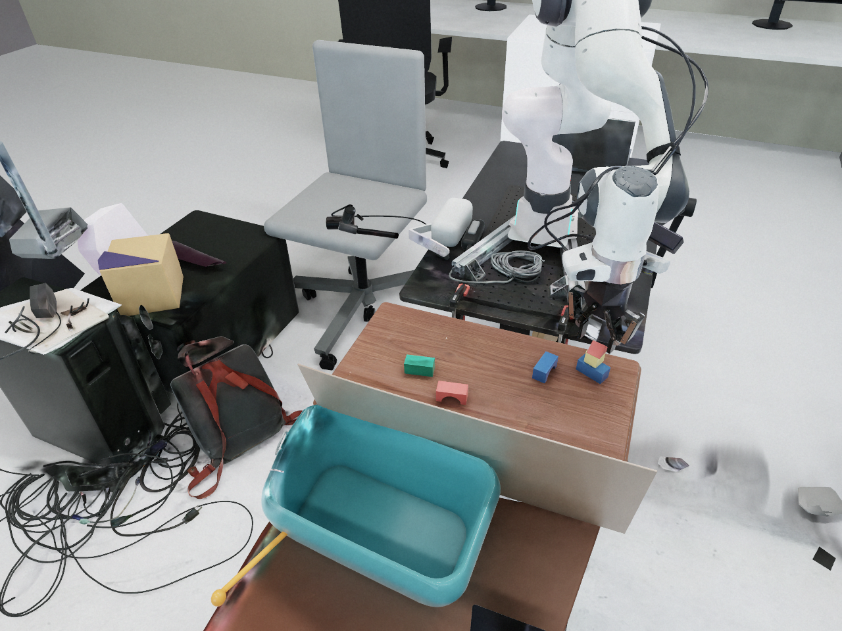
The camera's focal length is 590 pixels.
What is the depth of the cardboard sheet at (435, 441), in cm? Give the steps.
Real size: about 58.0 cm
Endpoints: (324, 408), (641, 502)
Apparent size = sqrt((641 - 324)^2 + (502 - 408)^2) = 331 px
Distance = focal length * real size / apparent size = 590 * 58.0 / 331 = 103.4 cm
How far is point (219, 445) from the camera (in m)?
1.919
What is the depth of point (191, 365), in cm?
184.7
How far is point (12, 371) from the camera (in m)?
1.796
